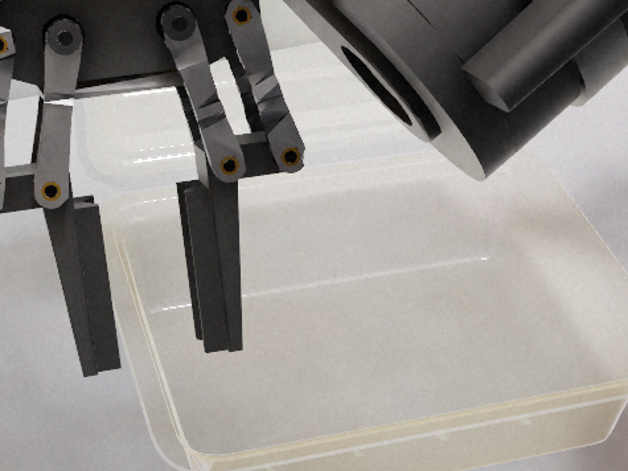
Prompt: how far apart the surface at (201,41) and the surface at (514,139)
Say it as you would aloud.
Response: sixteen centimetres

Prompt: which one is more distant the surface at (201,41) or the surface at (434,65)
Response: the surface at (201,41)

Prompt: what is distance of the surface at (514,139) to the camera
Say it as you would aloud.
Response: thirty-two centimetres

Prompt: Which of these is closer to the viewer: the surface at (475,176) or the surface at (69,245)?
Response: the surface at (475,176)

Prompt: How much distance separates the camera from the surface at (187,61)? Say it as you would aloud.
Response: forty-five centimetres

